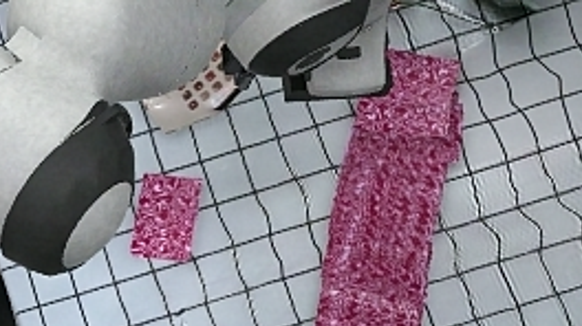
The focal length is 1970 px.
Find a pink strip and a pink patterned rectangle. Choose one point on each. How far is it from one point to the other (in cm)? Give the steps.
Pink strip: pixel (391, 272), depth ≈ 184.5 cm
Pink patterned rectangle: pixel (175, 232), depth ≈ 189.4 cm
Gap across the image ≈ 20.3 cm
Depth gap = 189.4 − 184.5 = 4.9 cm
Straight-line distance = √(gap across the image² + depth gap²) = √(20.3² + 4.9²) = 20.9 cm
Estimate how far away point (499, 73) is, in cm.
190.6
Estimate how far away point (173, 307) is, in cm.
186.8
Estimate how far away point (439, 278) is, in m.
1.842
